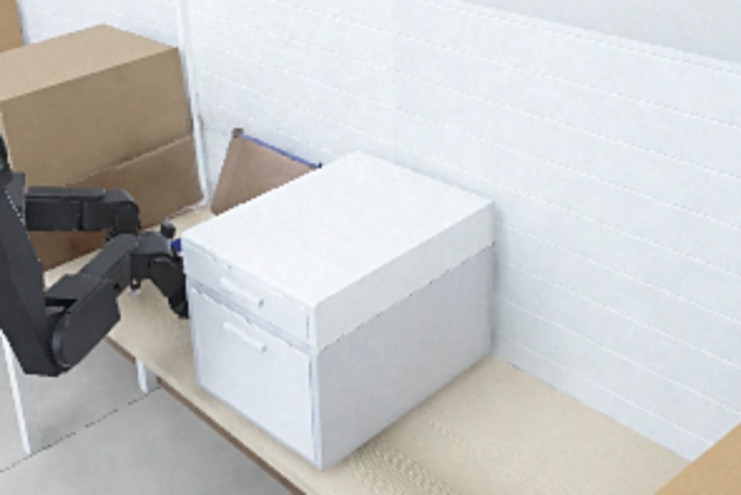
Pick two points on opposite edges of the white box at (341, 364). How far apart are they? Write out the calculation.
Physical size ≈ 53.0 cm
Edges: (196, 380), (489, 349)
Size in pixels = √((489 - 196)² + (380 - 349)²) = 295 px
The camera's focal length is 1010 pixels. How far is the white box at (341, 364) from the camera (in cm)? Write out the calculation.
Depth = focal length · physical size / size in pixels = 1010 · 53.0 / 295 = 181.5 cm
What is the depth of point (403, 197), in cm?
174.9
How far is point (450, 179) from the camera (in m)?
1.792
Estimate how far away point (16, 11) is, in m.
2.971
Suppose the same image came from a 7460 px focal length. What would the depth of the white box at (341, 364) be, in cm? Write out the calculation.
Depth = focal length · physical size / size in pixels = 7460 · 53.0 / 295 = 1340.3 cm
